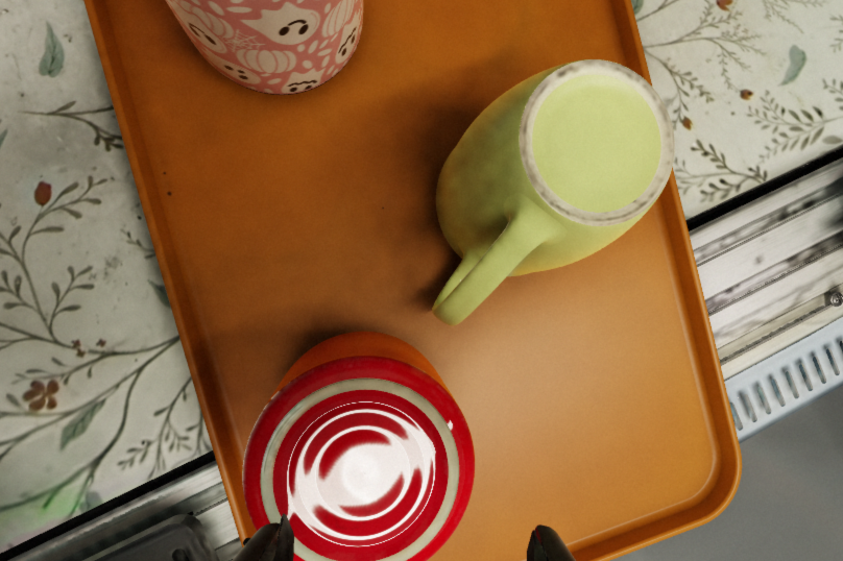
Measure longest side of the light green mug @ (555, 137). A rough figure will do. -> ~11 centimeters.
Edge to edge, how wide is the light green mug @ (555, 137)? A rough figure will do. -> ~7 centimeters.
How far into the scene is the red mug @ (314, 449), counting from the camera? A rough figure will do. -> ~17 centimeters.
